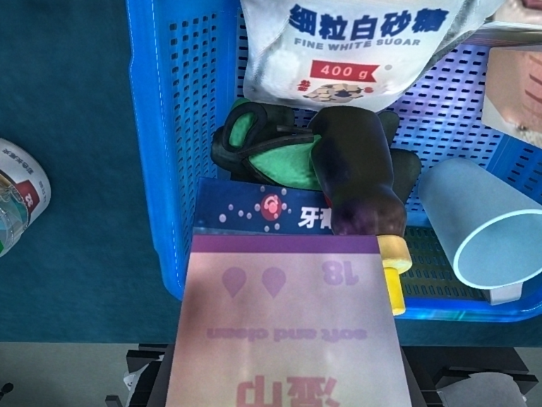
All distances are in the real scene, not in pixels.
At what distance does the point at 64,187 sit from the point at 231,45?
8.80 inches

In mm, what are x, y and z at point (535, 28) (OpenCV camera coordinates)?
(143, -95, 180)

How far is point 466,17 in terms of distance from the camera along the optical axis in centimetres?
17.2

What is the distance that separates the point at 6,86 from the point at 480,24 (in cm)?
35.1

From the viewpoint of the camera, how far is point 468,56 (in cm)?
26.9

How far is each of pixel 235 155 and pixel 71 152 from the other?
166mm

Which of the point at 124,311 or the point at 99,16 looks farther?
the point at 124,311

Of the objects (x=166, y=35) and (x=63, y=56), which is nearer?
(x=166, y=35)

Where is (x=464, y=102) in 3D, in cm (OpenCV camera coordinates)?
(16.9, -8.9, 29.0)

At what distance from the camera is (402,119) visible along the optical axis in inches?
11.92

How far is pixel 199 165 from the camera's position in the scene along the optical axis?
272mm

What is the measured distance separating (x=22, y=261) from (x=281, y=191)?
338 millimetres

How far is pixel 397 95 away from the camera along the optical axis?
237 millimetres

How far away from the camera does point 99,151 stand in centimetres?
31.6

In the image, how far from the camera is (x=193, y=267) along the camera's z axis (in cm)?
11.1

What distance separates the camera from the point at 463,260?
29.3 cm

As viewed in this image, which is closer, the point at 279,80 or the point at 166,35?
the point at 166,35

